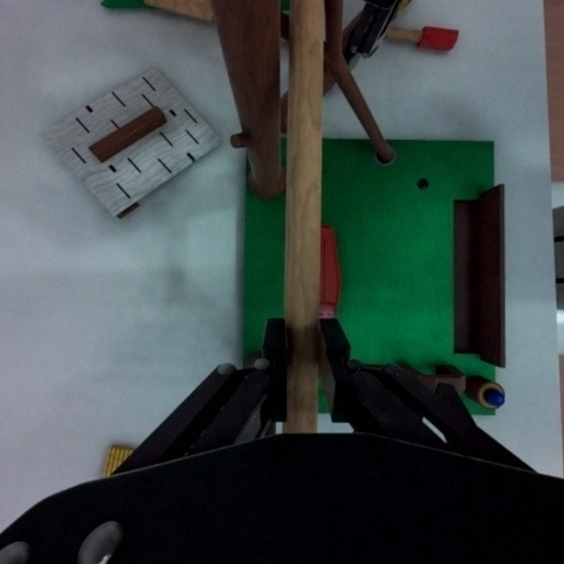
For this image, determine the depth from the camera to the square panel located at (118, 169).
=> 21.7 centimeters.
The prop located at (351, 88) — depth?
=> 14.8 centimeters.
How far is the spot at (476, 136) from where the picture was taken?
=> 24.1 centimeters.
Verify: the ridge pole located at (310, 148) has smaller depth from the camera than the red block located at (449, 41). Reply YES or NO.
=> YES.
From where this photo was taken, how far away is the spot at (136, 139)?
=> 22.1 centimeters.
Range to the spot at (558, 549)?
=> 3.0 centimeters.
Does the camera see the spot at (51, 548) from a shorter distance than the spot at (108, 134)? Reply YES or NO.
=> YES.
